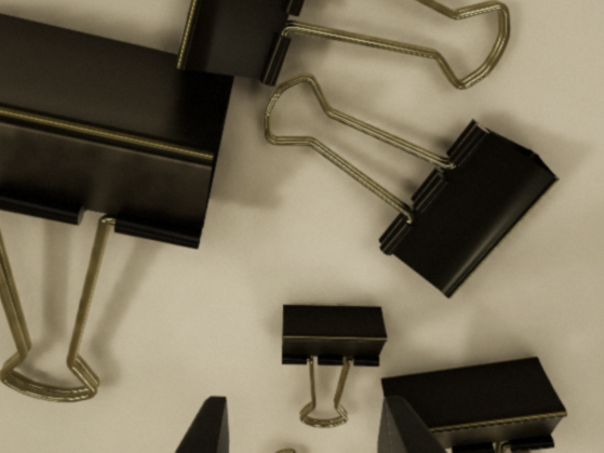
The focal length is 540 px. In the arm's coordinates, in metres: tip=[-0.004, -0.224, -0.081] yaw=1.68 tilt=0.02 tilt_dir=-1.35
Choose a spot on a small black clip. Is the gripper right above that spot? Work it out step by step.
Small black clip: pixel (339, 335)
Spot straight below the gripper: (301, 352)
Gap right in the image ≈ 0.007 m
Gap up in the image ≈ 0.007 m
Image right, in the arm's axes = (cos(yaw), sin(yaw)) = (cos(1.68), sin(1.68)) = (-0.109, 0.994)
Image up, in the arm's axes = (-sin(yaw), cos(yaw)) = (-0.994, -0.109)
Move = gap right × image right + gap up × image up = 0.007 × (-0.109, 0.994) + 0.007 × (-0.994, -0.109) = (-0.008, 0.006) m
Goal = tip + move = (-0.004, -0.224) + (-0.008, 0.006) = (-0.012, -0.218) m
Distance to move = √((-0.008)² + 0.006²) = 0.010 m
Lined up (within 0.02 m)? 0.010 < 0.02, so yes
